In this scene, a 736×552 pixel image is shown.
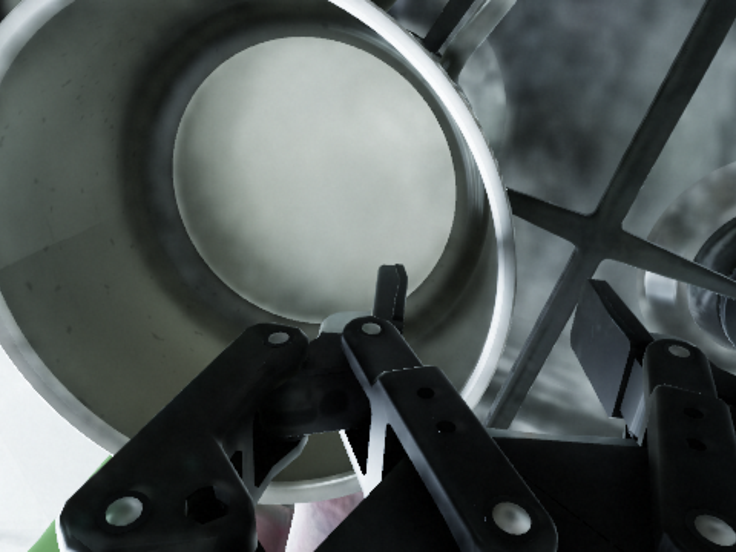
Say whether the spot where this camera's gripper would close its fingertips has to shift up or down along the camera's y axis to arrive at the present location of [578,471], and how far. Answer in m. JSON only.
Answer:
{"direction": "down", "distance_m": 0.024}

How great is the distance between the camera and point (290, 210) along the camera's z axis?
0.879ft

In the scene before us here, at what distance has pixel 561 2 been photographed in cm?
28.7

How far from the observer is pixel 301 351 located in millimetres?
116

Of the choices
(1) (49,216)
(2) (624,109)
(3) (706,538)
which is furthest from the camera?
(2) (624,109)

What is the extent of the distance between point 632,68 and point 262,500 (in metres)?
0.264

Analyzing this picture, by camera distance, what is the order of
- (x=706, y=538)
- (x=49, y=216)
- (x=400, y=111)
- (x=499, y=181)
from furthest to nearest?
(x=400, y=111), (x=49, y=216), (x=499, y=181), (x=706, y=538)

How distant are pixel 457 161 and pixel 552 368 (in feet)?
0.570

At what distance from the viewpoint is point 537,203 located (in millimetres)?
254

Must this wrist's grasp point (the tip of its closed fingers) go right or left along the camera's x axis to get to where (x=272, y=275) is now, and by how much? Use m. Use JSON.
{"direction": "left", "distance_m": 0.080}

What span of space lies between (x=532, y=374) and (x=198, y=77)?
0.673 feet

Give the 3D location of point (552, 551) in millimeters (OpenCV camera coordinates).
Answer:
(22, 33, 69)

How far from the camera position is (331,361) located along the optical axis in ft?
0.396

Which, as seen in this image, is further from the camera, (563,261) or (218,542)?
(563,261)

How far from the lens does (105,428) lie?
0.210 metres

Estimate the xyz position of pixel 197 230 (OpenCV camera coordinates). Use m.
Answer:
(-0.080, -0.021, 0.280)

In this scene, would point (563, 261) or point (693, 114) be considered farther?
point (563, 261)

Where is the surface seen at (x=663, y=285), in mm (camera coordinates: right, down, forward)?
(165, 6, 323)

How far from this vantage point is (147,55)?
0.229 m

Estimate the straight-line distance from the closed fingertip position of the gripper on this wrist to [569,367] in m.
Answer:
0.214

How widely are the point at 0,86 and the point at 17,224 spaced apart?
5.1 centimetres

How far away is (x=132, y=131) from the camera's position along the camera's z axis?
256 millimetres

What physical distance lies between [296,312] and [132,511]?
212mm

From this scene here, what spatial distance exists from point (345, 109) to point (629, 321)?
0.152m

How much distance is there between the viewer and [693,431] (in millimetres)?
90

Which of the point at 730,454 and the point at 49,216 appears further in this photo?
the point at 49,216

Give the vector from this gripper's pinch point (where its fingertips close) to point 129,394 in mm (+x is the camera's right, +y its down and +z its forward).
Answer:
(-125, 38, 55)
